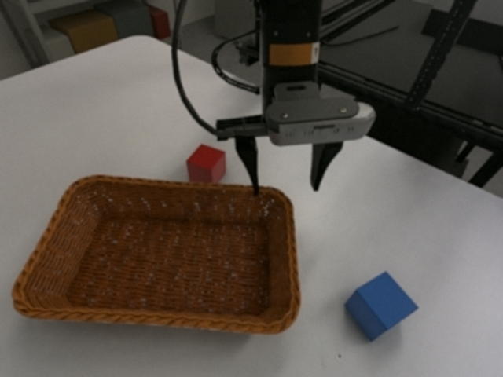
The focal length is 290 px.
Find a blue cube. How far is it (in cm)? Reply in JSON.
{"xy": [372, 308], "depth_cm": 31.2}
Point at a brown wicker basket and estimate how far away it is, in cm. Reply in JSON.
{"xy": [282, 304], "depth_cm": 31.9}
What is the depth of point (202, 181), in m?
0.469
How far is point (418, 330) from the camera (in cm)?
34.7
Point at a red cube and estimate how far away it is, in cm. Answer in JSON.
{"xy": [208, 159], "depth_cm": 45.6}
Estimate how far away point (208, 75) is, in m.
0.723
